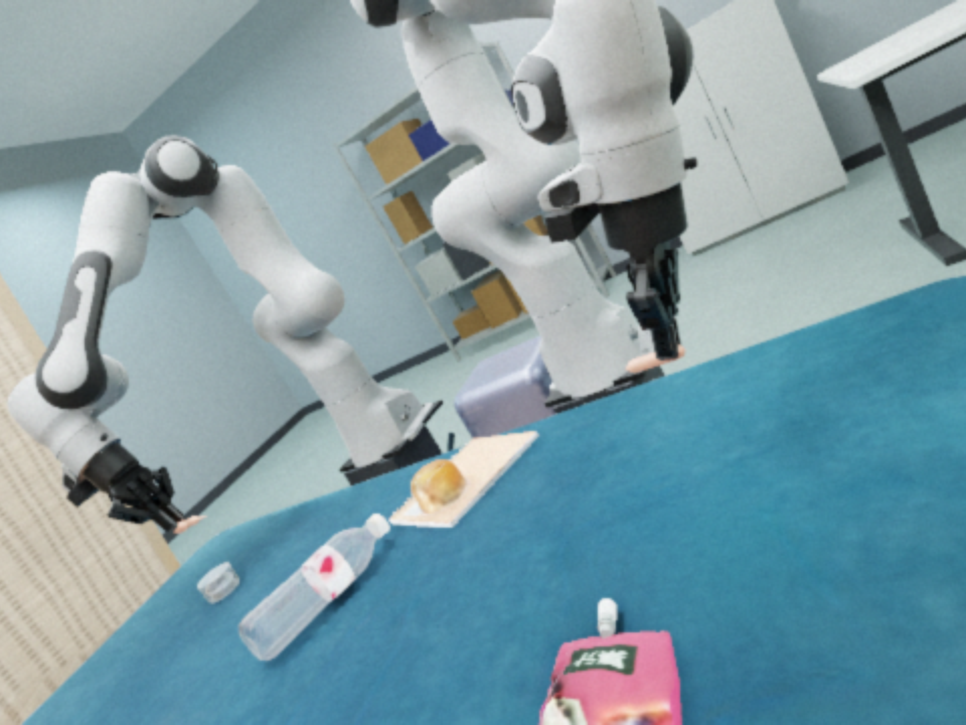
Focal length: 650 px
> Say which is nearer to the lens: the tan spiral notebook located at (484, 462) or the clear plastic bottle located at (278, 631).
the clear plastic bottle
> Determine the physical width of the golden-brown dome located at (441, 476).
75 mm
